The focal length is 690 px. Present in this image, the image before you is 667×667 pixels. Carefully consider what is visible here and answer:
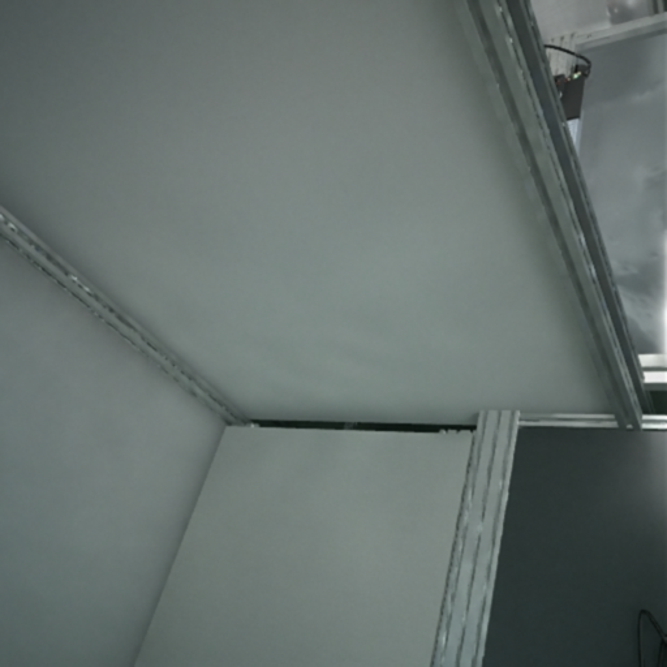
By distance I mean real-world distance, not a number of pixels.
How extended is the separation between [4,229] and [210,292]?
0.41 m

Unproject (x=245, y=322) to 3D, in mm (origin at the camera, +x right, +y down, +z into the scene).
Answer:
(-187, -24, 1478)

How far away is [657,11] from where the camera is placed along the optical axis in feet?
6.59

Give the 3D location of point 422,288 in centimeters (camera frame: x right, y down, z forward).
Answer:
(15.5, -7.8, 120.1)

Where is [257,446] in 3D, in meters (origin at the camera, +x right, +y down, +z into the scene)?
(-0.195, 0.288, 1.774)

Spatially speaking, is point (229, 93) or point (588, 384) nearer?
point (229, 93)

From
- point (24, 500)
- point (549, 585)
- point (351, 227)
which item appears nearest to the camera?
point (351, 227)

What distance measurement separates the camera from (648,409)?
55.95 inches

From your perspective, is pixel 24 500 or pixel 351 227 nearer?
pixel 351 227

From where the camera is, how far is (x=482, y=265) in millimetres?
1104

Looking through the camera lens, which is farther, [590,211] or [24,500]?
[24,500]

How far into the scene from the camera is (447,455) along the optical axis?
4.909ft

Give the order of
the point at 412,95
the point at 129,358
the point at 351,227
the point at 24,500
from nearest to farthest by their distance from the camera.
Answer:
the point at 412,95
the point at 351,227
the point at 24,500
the point at 129,358

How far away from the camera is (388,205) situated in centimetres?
104.5

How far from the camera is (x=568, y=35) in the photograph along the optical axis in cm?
213.2

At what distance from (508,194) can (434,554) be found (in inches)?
29.97

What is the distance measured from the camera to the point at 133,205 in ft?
4.02

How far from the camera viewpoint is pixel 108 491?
158.3 centimetres

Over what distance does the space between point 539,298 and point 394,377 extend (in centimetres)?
44.7

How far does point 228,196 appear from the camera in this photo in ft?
3.71

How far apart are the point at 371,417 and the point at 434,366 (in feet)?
1.13

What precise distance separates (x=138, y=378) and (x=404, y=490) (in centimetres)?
68.7

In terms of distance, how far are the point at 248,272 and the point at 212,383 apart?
1.879 feet
